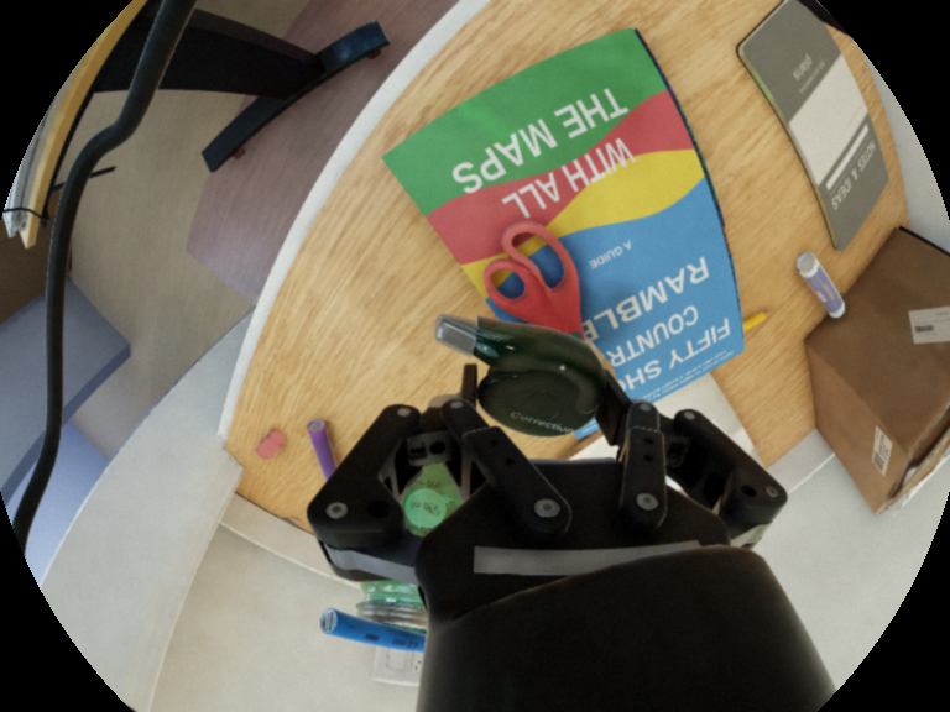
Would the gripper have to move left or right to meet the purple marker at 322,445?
Left.
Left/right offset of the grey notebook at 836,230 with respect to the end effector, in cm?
28.8 cm right.
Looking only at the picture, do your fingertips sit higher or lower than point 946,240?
Lower.
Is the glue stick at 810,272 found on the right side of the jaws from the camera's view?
Yes.
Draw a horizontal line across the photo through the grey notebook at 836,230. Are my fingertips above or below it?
Below.
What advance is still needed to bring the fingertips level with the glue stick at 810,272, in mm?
41 mm.
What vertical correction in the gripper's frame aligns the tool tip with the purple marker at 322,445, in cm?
11.5 cm down.
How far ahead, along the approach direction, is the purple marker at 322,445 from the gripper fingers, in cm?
8.4 cm.
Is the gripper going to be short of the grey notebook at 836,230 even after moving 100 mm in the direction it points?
No.
